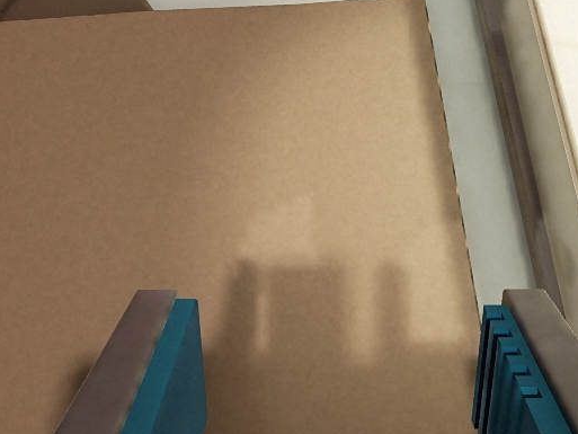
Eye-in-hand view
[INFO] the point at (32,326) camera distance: 0.237 m
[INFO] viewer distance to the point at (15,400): 0.229 m
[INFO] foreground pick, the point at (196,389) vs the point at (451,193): the point at (196,389)
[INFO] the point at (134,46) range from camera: 0.272 m
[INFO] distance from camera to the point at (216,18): 0.277 m
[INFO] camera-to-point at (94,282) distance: 0.242 m
